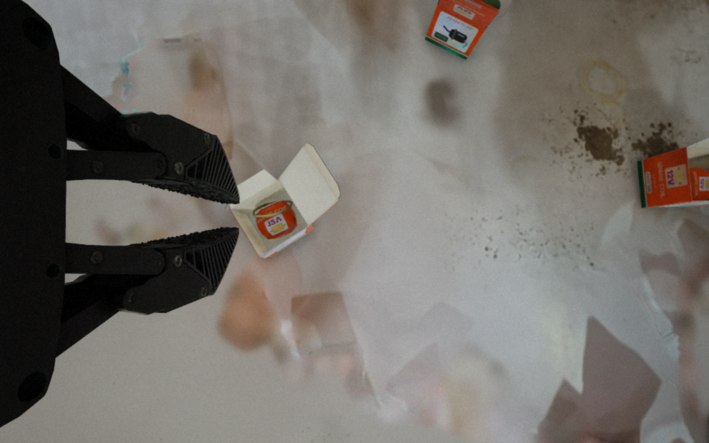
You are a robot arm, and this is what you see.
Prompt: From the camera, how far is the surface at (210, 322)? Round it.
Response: 31 cm

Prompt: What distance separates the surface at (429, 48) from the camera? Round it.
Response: 33 cm

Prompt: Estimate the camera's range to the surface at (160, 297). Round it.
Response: 12 cm

